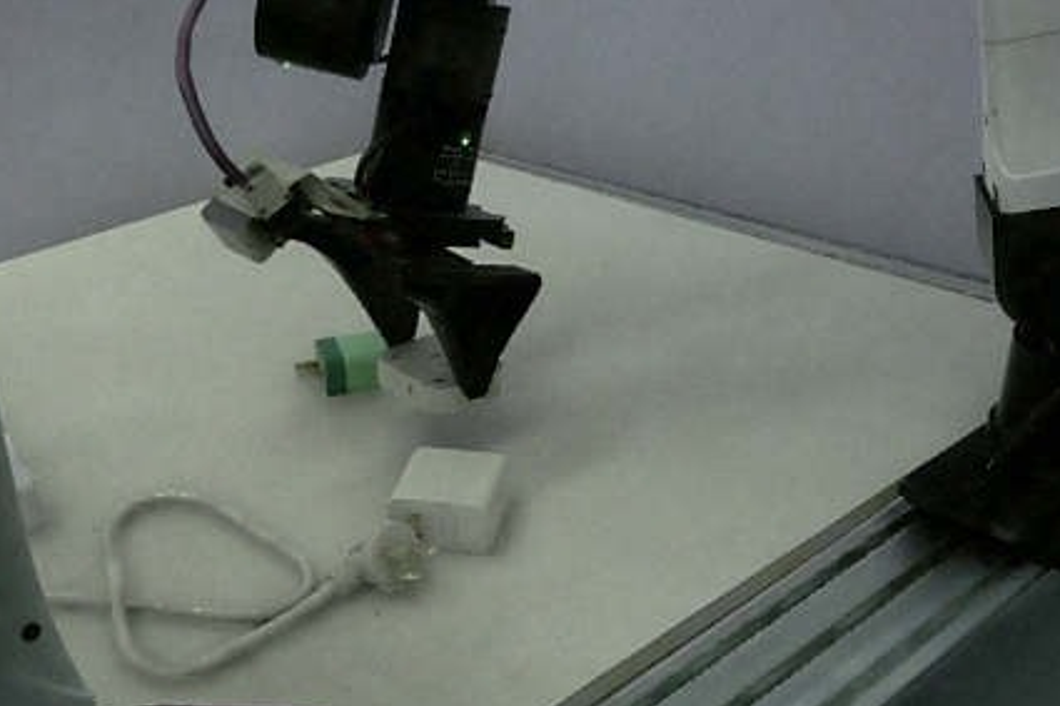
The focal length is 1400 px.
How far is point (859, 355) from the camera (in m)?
0.915
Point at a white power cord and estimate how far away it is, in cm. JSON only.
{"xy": [387, 547], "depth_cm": 69.1}
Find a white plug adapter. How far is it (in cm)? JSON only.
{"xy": [420, 357], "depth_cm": 81.1}
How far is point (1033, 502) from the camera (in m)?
0.703
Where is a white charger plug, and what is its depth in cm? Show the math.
Position in the image: (457, 482)
Endpoints: (391, 494), (505, 507)
Apparent span = sqrt((505 - 391)**2 + (507 - 494)**2) = 115 px
Physical span ~ 6.4 cm
Distance from the camera = focal length * physical span / apparent span = 1400 * 6.4 / 115 = 77.9 cm
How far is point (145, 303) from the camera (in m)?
1.045
